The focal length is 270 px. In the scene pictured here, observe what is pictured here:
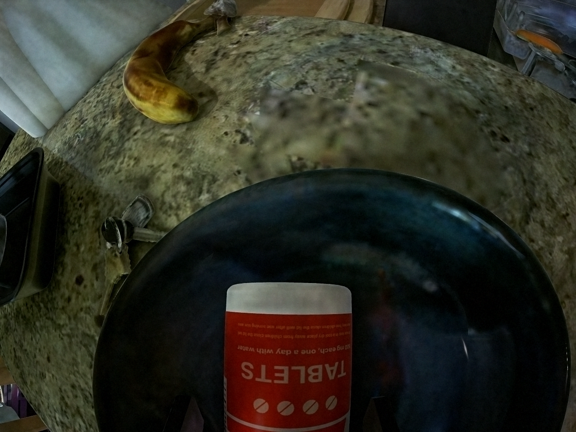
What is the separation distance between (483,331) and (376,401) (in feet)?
0.20

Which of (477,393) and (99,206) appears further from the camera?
(99,206)

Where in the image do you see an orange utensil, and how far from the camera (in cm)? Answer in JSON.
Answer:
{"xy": [527, 34], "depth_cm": 21.9}

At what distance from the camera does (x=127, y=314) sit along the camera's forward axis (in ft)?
0.30

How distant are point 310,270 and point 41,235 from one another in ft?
0.73

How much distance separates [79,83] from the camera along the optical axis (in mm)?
245

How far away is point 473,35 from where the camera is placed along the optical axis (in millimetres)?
204

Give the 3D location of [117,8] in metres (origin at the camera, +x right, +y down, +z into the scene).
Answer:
(-0.223, -0.272, 0.226)

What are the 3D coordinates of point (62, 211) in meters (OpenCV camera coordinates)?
(-0.215, -0.004, 0.193)

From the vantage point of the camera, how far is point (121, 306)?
0.09m

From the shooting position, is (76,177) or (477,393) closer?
(477,393)

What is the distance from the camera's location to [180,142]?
192 mm

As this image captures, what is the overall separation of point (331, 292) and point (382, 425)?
5.1 cm

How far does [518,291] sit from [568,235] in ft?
0.41

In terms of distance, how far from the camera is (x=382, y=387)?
0.349 ft

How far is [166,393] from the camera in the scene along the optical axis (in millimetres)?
107

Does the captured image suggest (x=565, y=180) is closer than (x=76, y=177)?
Yes

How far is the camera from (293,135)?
0.18 metres
